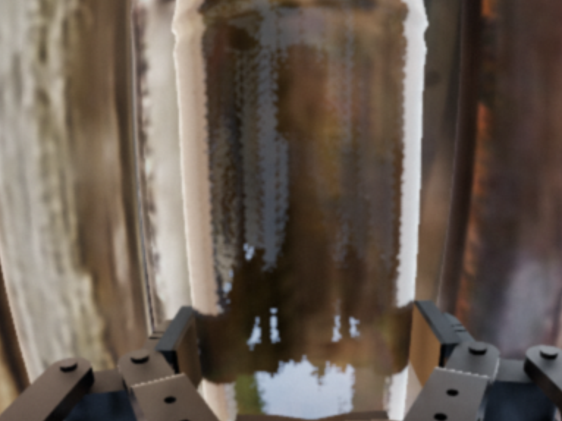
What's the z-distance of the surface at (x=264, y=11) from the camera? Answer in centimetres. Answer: approx. 9.5 centimetres
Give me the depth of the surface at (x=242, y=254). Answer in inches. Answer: approx. 4.3 inches
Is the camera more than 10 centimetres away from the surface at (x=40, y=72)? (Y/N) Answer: Y
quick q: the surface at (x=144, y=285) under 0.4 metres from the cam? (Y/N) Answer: Y
